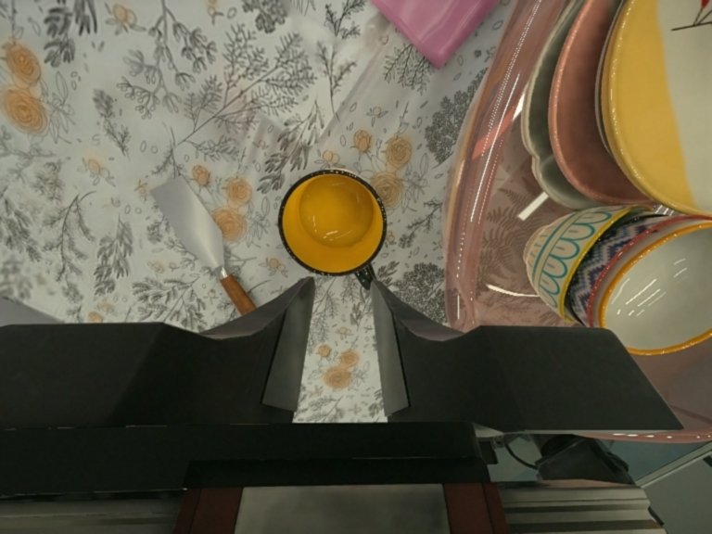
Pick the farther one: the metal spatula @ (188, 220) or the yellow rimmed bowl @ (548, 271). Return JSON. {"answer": "metal spatula"}
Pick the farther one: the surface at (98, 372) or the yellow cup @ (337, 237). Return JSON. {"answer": "yellow cup @ (337, 237)"}
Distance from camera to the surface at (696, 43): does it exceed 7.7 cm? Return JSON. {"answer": true}
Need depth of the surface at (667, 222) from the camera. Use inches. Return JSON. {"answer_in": 7.0}
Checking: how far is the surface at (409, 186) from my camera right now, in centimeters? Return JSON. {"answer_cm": 27.5}
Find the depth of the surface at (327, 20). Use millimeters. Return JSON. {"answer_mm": 218}
